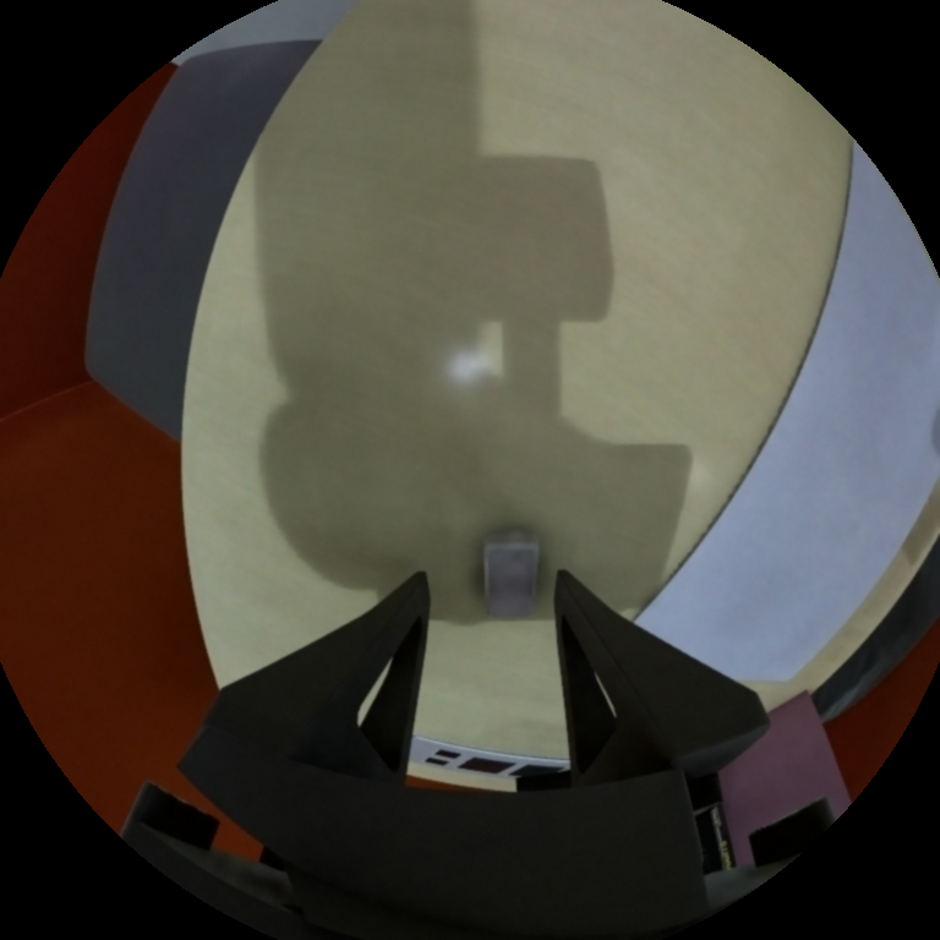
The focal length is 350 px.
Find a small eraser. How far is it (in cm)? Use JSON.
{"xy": [520, 570], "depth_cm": 10.5}
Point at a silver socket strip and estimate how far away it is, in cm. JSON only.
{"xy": [443, 750], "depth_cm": 19.3}
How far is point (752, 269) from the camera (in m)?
0.070
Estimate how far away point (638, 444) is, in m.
0.097
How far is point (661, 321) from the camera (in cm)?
8.2
